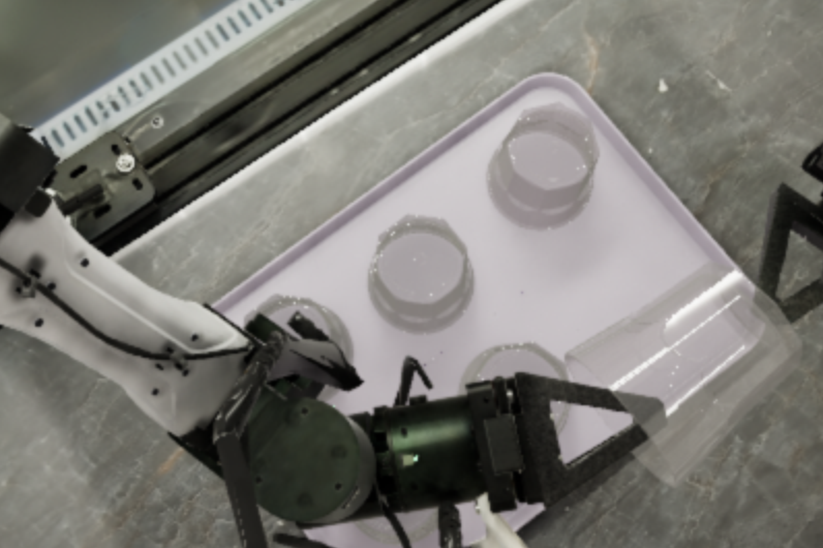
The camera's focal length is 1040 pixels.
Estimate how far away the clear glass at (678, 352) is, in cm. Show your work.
Actual size ≈ 7.0 cm
Edges: (637, 311), (742, 416)
Size in pixels = √((742 − 637)² + (416 − 311)²) = 148 px
Depth = focal length × actual size ÷ size in pixels = 1040 × 7.0 ÷ 148 = 49.2 cm
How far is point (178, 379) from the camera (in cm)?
52.6
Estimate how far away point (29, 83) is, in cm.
88.7
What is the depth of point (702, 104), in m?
0.835
